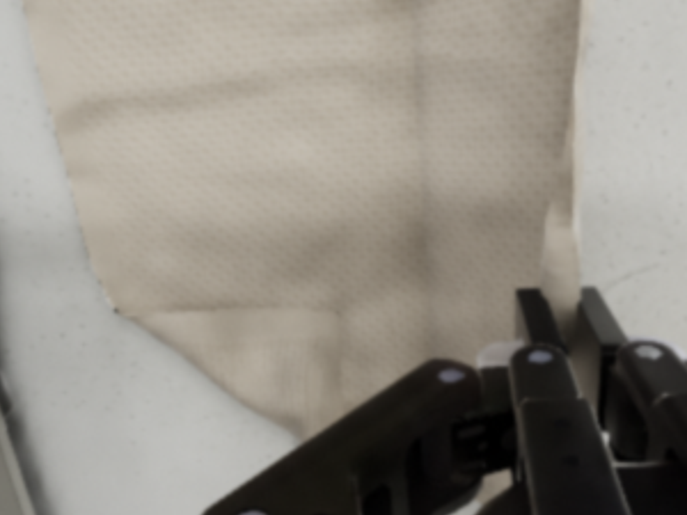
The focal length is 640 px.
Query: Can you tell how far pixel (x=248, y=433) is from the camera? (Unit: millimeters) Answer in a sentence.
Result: In this image, the depth of pixel (x=248, y=433) is roughly 376 millimeters.
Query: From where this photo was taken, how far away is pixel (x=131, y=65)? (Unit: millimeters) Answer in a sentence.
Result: The distance between the lens and pixel (x=131, y=65) is 316 millimeters.
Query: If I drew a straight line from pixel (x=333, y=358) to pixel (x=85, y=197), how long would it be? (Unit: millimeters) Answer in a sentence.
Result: The distance separating pixel (x=333, y=358) and pixel (x=85, y=197) is roughly 146 millimeters.
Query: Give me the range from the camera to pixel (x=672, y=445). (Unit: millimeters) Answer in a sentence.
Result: Measured from the camera, pixel (x=672, y=445) is 89 millimeters away.
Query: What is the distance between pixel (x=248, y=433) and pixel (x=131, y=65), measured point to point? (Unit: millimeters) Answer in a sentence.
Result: The estimated distance from pixel (x=131, y=65) to pixel (x=248, y=433) is 202 millimeters.
